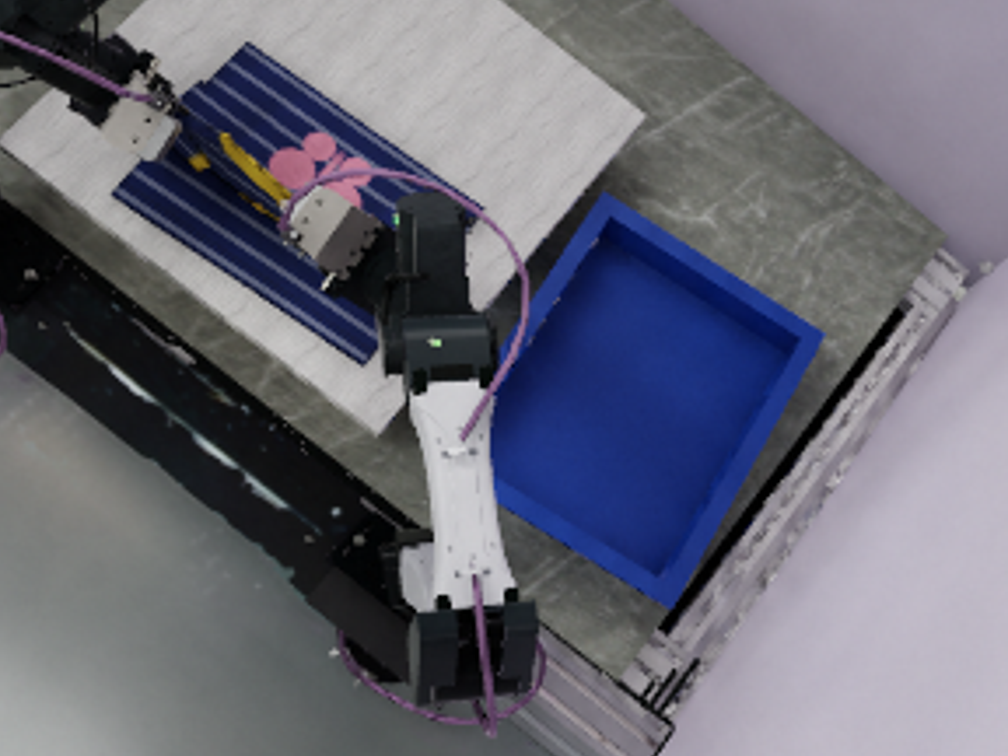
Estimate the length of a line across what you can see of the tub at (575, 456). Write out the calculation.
Actual size ≈ 37.0 cm
Edges: (550, 538), (717, 266)
Apparent size = √((717 - 550)² + (538 - 266)²) = 319 px
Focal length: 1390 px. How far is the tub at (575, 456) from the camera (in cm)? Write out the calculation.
Depth = focal length · actual size / apparent size = 1390 · 37.0 / 319 = 161.2 cm
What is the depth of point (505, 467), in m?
1.528
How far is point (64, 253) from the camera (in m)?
1.469
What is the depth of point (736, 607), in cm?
160.8
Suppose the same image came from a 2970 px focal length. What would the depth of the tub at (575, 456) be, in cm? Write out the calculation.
Depth = focal length · actual size / apparent size = 2970 · 37.0 / 319 = 344.5 cm
